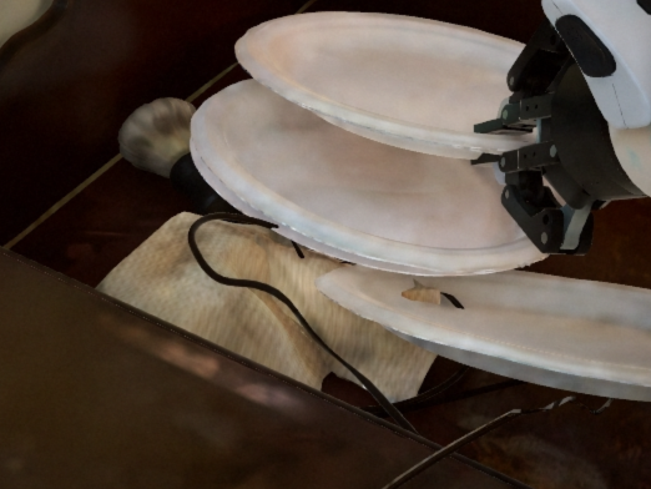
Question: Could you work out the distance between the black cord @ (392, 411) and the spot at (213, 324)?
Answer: 0.147m

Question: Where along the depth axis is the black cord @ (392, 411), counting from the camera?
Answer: 0.462m

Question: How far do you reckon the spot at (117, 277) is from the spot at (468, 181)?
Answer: 0.273m

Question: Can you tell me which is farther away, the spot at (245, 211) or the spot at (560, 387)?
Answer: the spot at (245, 211)

